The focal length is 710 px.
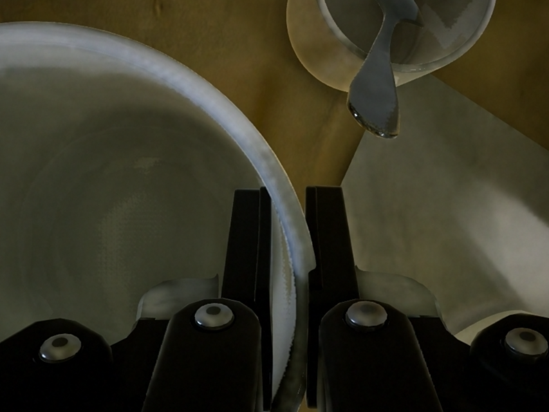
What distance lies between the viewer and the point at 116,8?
0.38 metres

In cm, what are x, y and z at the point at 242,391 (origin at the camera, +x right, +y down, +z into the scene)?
(-0.3, 2.1, 7.9)

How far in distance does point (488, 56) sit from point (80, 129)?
29.6 centimetres

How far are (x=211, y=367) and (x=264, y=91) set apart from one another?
32.3cm

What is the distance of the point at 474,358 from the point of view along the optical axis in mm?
85

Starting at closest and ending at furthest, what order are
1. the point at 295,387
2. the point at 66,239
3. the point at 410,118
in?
1. the point at 295,387
2. the point at 66,239
3. the point at 410,118

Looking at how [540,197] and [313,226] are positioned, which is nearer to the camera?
[313,226]

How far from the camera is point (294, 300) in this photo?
11.1 cm

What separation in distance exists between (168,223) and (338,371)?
4.77 inches

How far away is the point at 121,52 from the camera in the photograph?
0.337 ft

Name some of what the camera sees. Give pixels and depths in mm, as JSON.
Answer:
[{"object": "silver utensil", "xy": [367, 93], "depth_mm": 248}]

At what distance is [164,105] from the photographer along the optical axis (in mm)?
175

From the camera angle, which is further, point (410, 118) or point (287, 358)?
point (410, 118)

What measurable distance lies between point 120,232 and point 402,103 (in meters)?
0.25

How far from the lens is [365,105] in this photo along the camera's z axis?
9.37 inches

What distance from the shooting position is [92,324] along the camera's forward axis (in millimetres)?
195

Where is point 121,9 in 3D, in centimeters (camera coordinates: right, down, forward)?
(-8.2, -10.5, 38.4)

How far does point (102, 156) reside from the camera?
192mm
